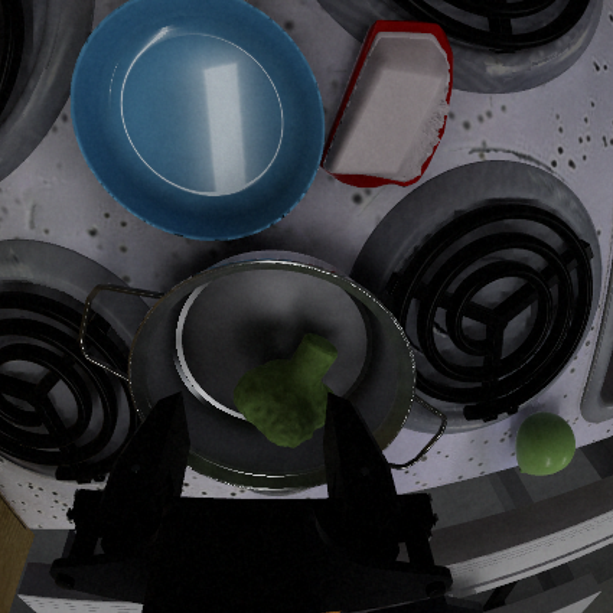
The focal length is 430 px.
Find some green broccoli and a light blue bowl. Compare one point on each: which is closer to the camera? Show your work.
Green broccoli: at (271, 388), depth ~ 14.9 cm
Light blue bowl: at (193, 100), depth ~ 12.4 cm
Depths: 12.4 < 14.9
Closer to the camera: light blue bowl
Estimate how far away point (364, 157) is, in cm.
11.6
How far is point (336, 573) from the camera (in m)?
0.085
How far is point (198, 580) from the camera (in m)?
0.062
